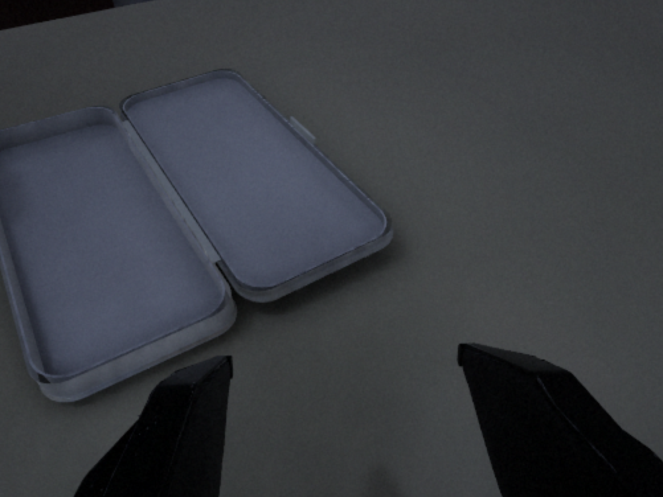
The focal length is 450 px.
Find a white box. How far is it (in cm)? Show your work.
Pixel: (86, 235)
Edge pixels: (2, 274), (351, 178)
Span in the image = sqrt((351 - 2)^2 + (274 - 178)^2) = 362 px
Physical span: about 18.5 cm
Depth = focal length * physical span / span in the image = 450 * 18.5 / 362 = 23.0 cm
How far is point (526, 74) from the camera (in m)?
0.37
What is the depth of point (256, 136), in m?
0.29
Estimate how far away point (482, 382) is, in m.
0.09
